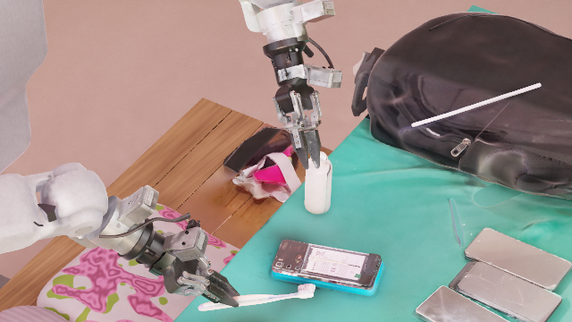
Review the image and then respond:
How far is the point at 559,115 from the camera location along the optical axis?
3.365 metres

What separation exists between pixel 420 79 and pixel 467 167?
0.749ft

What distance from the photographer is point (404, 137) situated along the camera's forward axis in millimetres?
3368

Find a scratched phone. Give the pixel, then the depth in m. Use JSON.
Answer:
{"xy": [526, 300], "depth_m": 3.115}

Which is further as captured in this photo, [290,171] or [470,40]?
[290,171]

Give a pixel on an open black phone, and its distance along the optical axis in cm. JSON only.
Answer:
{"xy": [289, 259], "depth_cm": 317.4}

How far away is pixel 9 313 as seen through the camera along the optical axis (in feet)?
11.506

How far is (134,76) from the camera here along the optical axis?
4.841 meters

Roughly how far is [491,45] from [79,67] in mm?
1598

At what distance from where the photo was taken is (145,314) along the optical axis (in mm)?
3509

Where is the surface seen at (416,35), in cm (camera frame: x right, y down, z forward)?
(23.6, -22.7, 357.2)

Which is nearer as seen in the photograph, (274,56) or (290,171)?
(274,56)

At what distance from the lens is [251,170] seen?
150.88 inches

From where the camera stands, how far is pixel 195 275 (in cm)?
289.6

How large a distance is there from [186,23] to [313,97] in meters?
1.942

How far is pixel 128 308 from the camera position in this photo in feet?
11.556

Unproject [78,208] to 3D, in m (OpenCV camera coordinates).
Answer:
(-0.293, 0.067, 2.791)

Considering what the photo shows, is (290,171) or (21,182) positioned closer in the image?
(21,182)

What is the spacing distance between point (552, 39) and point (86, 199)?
3.639 ft
